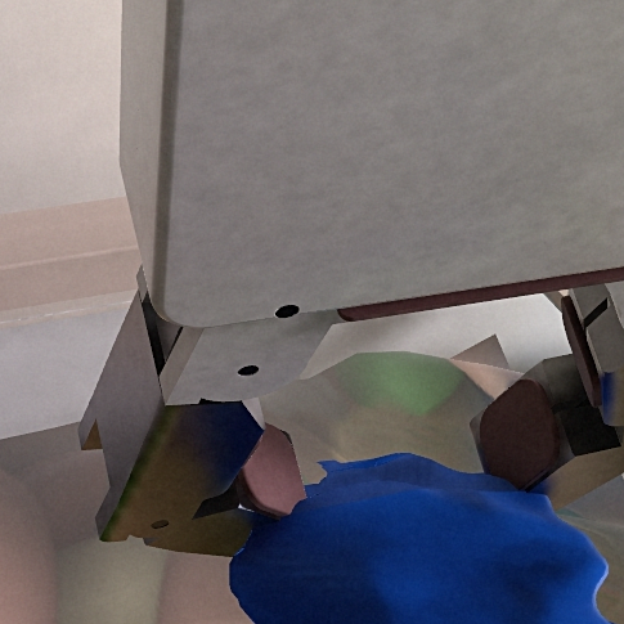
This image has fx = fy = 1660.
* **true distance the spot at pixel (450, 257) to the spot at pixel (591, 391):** 111 millimeters
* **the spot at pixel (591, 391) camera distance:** 449 millimeters
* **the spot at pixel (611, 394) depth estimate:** 443 millimeters
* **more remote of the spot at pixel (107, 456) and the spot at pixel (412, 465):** The spot at pixel (412, 465)
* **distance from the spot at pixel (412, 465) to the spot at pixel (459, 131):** 217 millimeters
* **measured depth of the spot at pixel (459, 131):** 314 millimeters
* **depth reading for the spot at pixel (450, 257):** 354 millimeters
